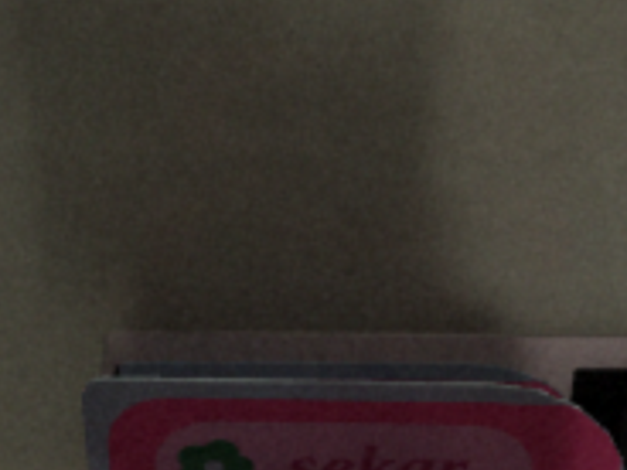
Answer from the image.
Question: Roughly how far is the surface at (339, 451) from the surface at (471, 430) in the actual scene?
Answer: 0.7 inches

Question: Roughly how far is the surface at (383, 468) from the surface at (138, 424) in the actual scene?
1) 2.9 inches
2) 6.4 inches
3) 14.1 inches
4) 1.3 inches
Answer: 4)

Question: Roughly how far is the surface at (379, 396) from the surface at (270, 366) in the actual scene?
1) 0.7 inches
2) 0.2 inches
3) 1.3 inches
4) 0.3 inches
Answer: 3)

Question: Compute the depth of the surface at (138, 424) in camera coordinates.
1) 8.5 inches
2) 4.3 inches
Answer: 1)

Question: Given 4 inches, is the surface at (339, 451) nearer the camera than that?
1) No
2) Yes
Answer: 1)

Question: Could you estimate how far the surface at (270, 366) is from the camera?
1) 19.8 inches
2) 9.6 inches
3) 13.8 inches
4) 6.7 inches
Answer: 2)

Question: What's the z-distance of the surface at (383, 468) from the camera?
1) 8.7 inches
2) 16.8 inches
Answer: 1)

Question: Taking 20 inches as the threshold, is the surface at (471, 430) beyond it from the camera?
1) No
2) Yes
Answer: 1)

